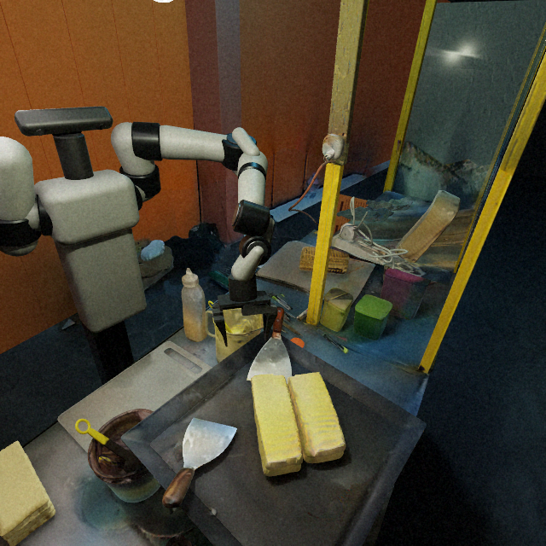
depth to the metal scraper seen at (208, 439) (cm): 60
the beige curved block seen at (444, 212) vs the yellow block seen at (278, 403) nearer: yellow block
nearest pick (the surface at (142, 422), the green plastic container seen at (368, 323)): surface at (142, 422)
